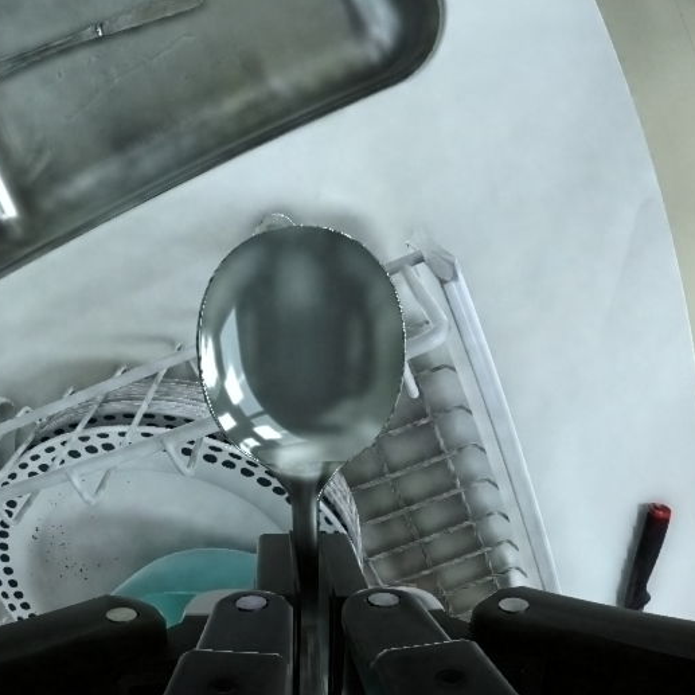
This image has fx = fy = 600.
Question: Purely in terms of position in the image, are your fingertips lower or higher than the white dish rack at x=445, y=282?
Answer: Lower.

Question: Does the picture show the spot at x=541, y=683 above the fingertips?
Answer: Nope.

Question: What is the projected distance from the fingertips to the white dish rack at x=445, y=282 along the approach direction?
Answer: Approx. 5 inches.

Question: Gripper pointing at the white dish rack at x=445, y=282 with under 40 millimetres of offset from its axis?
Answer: Nope.

